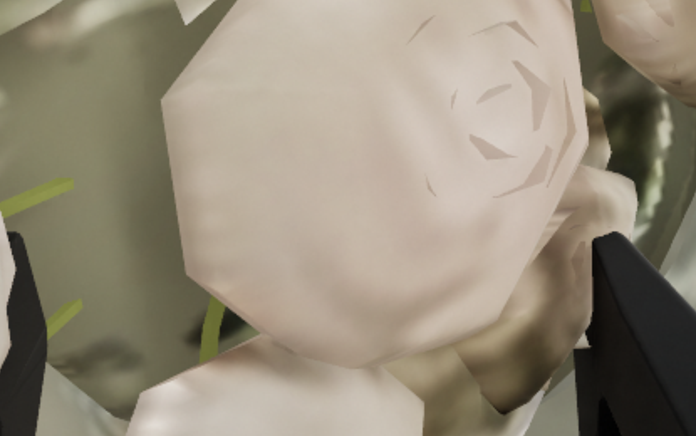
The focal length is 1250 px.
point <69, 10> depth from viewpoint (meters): 0.118
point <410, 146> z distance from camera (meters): 0.083
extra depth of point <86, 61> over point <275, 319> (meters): 0.033
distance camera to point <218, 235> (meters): 0.083
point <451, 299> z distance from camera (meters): 0.089
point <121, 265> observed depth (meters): 0.125
